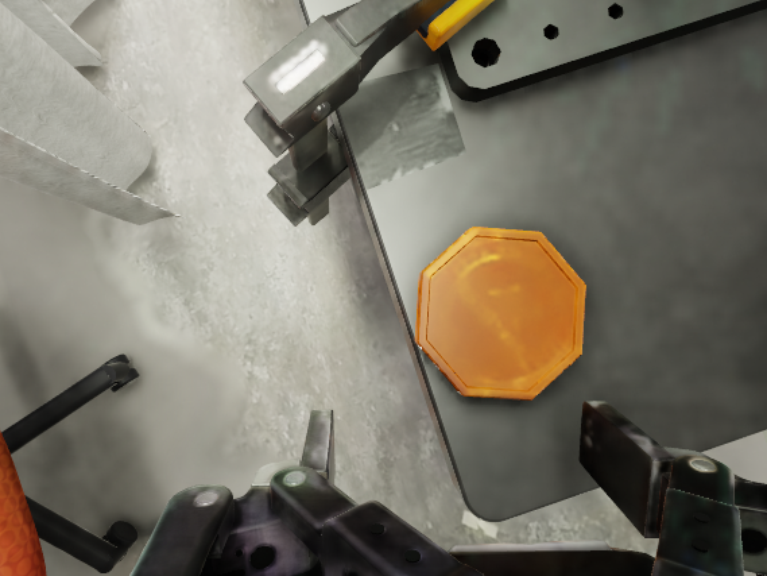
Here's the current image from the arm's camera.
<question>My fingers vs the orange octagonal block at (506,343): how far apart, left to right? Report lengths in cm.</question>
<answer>2.6 cm right, more or less.</answer>
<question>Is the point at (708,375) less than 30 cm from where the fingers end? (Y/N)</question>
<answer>Y</answer>
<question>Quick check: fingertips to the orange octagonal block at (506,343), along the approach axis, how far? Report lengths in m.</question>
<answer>0.026 m ahead.</answer>
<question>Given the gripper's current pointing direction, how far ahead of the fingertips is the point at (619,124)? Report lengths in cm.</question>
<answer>About 5.1 cm.</answer>
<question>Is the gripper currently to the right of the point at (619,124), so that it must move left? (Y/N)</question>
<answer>N</answer>
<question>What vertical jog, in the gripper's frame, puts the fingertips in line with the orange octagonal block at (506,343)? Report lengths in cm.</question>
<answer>It's 1.9 cm up.</answer>
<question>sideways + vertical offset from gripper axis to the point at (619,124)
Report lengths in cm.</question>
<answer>The gripper should go 7.3 cm right and 10.1 cm up.</answer>
